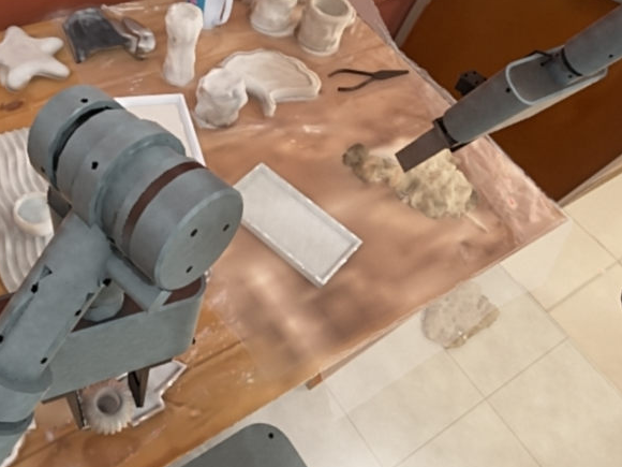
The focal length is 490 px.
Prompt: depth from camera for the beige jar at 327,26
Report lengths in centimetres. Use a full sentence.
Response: From the viewpoint of this photo, the beige jar at 327,26 is 92.5cm away.

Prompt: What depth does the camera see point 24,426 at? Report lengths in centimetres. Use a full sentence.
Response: Point 24,426 has a depth from the camera of 20.4cm.

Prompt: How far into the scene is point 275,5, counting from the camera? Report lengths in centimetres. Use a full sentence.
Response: The distance between the camera and point 275,5 comes out to 90.9cm.

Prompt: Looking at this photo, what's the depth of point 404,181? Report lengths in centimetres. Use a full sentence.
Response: In this image, the depth of point 404,181 is roughly 82.8cm.

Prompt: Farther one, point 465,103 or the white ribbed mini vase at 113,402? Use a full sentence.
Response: Of point 465,103 and the white ribbed mini vase at 113,402, the camera is farther from point 465,103.

